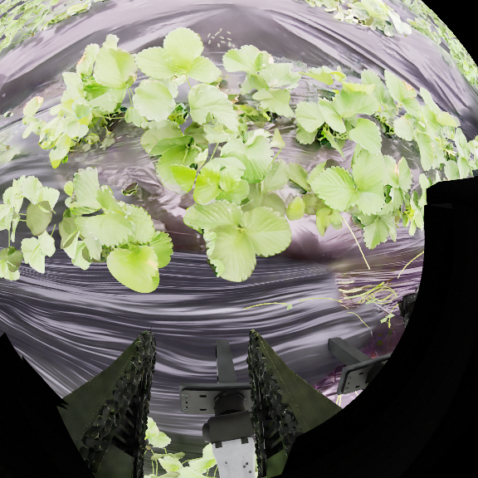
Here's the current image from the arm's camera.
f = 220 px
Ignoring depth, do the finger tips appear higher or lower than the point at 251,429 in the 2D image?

The finger tips are higher in the 2D image.

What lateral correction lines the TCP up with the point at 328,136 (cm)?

It's 21 centimetres right.

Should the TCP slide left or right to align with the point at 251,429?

That's right.

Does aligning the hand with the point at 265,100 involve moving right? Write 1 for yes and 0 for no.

1

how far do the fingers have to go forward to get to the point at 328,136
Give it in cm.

29 centimetres in the pointing direction.

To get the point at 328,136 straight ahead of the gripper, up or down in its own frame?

It's up in the gripper's frame.

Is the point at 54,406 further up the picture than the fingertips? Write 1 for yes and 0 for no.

0.

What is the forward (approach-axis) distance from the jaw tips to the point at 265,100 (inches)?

The point at 265,100: 13 inches.

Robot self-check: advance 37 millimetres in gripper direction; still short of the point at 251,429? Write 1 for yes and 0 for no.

0

